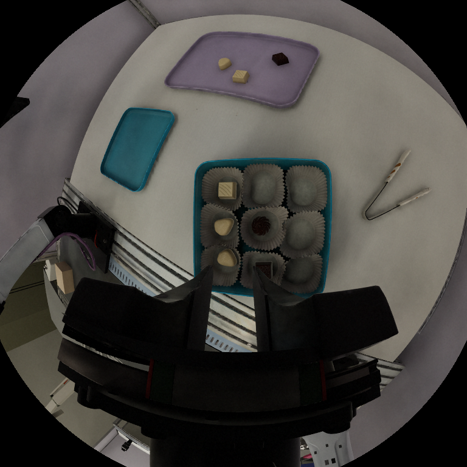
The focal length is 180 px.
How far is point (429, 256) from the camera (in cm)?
19.1
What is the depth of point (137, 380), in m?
0.023
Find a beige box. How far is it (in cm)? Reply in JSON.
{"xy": [62, 272], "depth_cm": 39.5}
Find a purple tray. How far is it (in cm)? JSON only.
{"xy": [245, 56], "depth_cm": 24.2}
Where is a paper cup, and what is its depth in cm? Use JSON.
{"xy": [302, 238], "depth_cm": 25.5}
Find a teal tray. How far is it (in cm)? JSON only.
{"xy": [142, 124], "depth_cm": 31.5}
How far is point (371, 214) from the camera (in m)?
0.226
